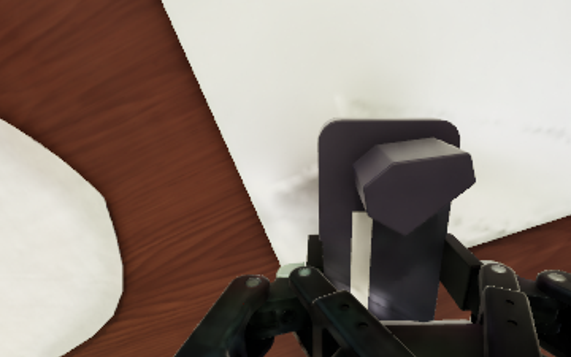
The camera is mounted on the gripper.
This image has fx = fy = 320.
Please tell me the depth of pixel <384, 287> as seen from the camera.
148 mm
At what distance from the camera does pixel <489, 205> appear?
174 mm
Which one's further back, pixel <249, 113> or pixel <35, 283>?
Pixel <35, 283>
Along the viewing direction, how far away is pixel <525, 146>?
165 mm
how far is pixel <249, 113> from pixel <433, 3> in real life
105 mm
